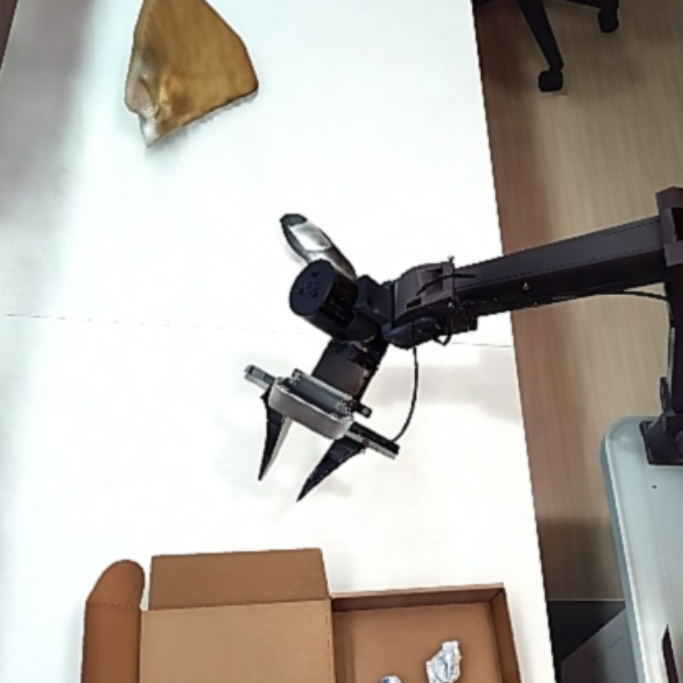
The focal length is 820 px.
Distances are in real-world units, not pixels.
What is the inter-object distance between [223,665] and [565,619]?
942mm

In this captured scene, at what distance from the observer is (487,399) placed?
103.2 centimetres

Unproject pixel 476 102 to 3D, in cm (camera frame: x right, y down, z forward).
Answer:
(21.2, -37.2, 130.9)

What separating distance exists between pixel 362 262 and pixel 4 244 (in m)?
0.45

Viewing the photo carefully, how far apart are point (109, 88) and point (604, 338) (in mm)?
1328

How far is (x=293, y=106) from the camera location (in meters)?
1.25

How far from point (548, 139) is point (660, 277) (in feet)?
5.88

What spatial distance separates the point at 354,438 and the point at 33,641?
14.93 inches

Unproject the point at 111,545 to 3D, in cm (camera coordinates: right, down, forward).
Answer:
(-24.5, 21.8, 87.8)

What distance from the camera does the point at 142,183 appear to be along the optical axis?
1.14m

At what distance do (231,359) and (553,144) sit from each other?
164.9 cm

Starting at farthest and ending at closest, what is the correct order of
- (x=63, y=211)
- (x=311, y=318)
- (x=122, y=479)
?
(x=63, y=211) > (x=122, y=479) > (x=311, y=318)

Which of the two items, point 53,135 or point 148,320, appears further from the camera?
point 53,135

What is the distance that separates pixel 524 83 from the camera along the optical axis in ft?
8.14

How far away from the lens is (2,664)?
0.81 m

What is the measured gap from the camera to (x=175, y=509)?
908 mm

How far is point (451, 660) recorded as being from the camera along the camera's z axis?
0.82 m

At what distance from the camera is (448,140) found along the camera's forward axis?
125.8cm

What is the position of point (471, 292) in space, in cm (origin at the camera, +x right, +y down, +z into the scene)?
(11.8, -4.4, 74.4)

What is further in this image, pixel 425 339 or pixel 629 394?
pixel 629 394

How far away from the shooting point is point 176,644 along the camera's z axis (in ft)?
2.54

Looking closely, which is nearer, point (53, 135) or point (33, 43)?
point (53, 135)

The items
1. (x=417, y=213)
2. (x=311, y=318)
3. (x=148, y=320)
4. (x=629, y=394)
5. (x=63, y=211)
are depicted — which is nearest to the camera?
(x=311, y=318)
